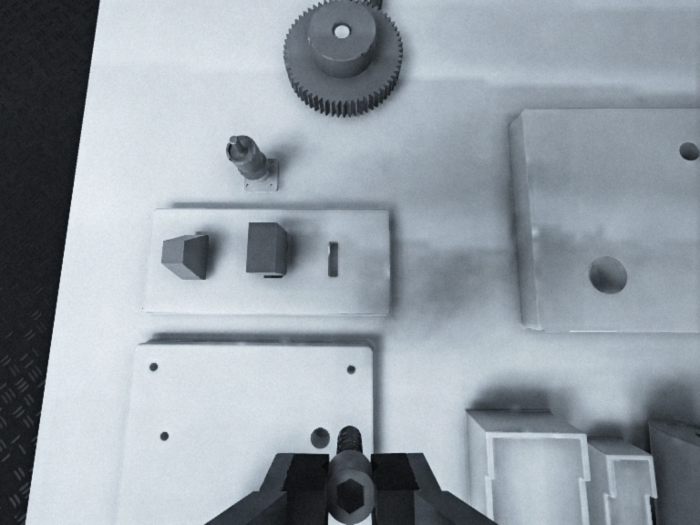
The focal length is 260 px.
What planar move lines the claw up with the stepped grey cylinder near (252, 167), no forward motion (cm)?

4.3 left, 10.8 up

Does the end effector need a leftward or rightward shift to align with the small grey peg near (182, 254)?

left

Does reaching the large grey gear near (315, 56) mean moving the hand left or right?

left

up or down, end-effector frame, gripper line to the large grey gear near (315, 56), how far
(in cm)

16.8 up

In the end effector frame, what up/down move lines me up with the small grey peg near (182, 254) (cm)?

6.9 up

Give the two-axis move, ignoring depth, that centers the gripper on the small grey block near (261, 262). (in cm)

3.6 left, 6.6 up

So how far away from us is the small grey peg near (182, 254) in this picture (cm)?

10.8

